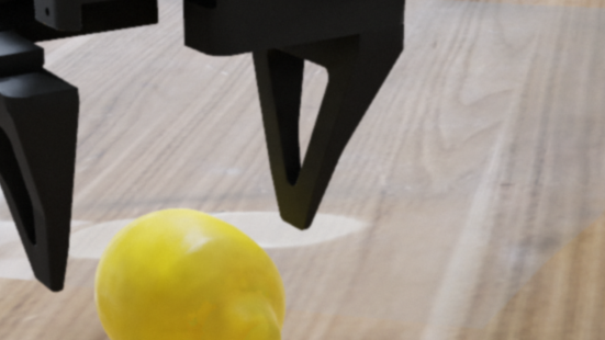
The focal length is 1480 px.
camera depth of the spot at (258, 269) - 0.47 m.
estimated depth of the yellow lemon seen at (172, 290) - 0.46 m.
sensor-to-spot at (301, 56) distance - 0.49 m.
the spot at (384, 7) depth from viewpoint - 0.46 m.
estimated depth of the spot at (23, 165) - 0.42 m.
the spot at (141, 318) depth estimate - 0.47 m.
the spot at (312, 17) range from camera - 0.45 m.
true distance the spot at (258, 269) to the yellow lemon seen at (172, 290) - 0.03 m.
